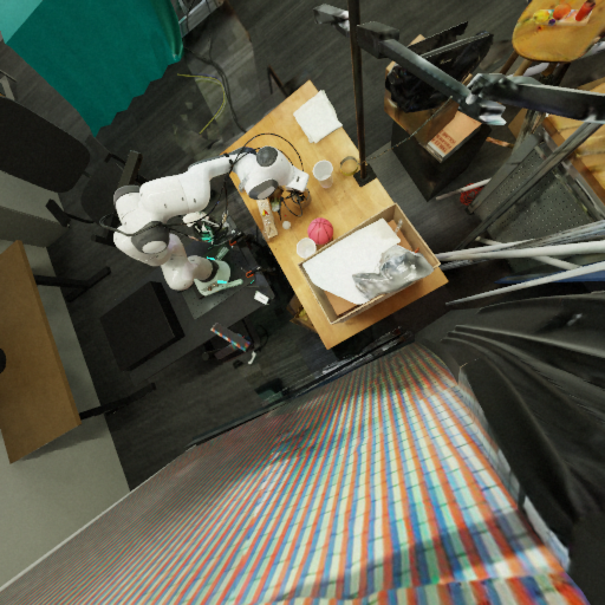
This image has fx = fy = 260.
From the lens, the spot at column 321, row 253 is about 36.2in away.
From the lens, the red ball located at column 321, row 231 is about 43.6in away.
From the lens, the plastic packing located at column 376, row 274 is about 32.3in away.
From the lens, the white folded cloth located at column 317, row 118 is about 48.6in away.
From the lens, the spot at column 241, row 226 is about 89.7in away.
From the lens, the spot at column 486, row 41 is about 43.5in away.
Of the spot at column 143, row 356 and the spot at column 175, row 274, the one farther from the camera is the spot at column 143, row 356.
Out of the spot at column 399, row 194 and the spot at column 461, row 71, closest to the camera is the spot at column 461, row 71.
